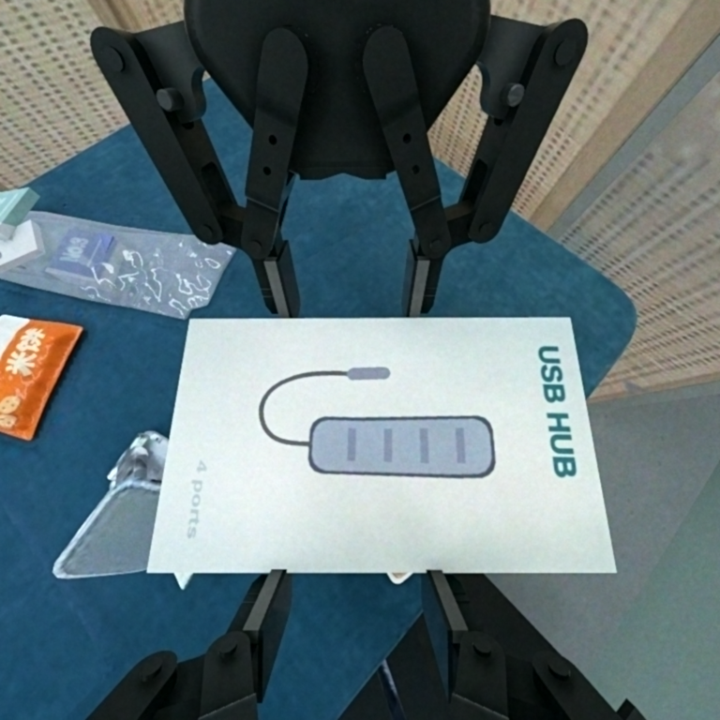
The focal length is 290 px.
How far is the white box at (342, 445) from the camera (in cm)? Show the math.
Real size ≈ 19.4 cm
Opposite edges: (168, 445), (593, 445)
Size in the image = 593 − 168 = 425 px
Distance = focal length × real size / size in the image = 290 × 19.4 / 425 = 13.2 cm
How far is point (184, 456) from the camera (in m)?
0.129
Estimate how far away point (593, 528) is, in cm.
12.2
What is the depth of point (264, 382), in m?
0.137
